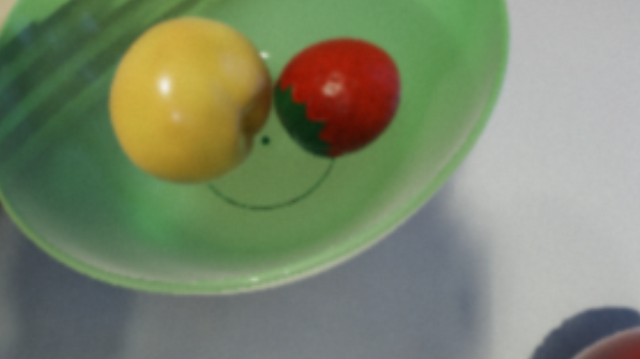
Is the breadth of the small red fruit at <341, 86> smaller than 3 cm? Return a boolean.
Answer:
false
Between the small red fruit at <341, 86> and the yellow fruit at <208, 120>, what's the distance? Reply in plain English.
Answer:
Roughly 4.3 cm.
